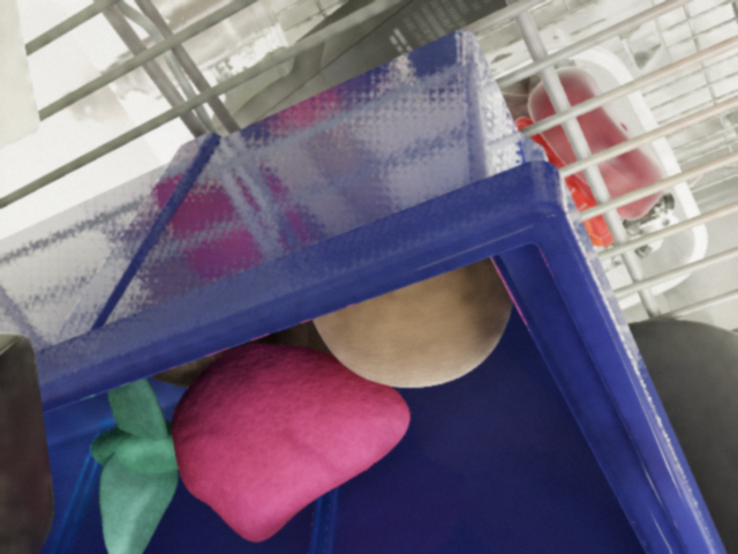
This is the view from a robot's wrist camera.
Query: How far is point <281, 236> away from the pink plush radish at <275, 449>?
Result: 8.6 cm
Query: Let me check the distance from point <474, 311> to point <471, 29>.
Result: 10.2 cm
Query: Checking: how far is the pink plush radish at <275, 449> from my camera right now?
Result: 24.4 cm
